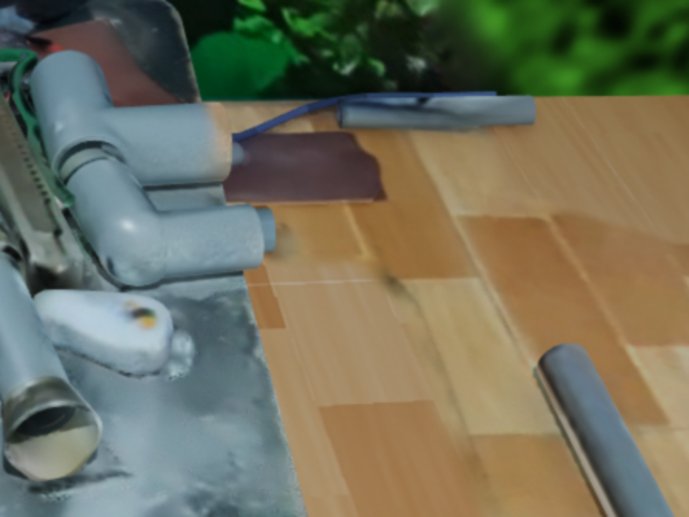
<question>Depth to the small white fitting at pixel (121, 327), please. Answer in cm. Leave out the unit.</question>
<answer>48.8</answer>
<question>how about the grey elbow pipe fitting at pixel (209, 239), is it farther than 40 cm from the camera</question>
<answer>Yes</answer>
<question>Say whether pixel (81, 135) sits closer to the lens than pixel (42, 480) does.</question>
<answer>No</answer>
